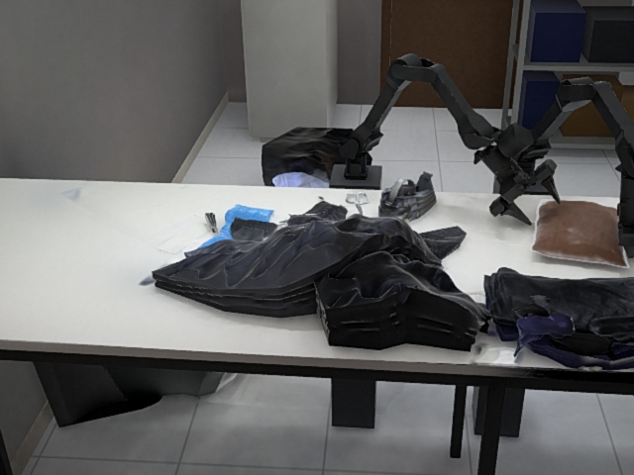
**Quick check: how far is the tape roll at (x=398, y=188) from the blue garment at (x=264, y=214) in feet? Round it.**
1 ft

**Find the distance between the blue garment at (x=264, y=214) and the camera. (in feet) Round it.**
7 ft

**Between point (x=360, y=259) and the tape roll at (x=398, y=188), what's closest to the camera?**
Point (x=360, y=259)

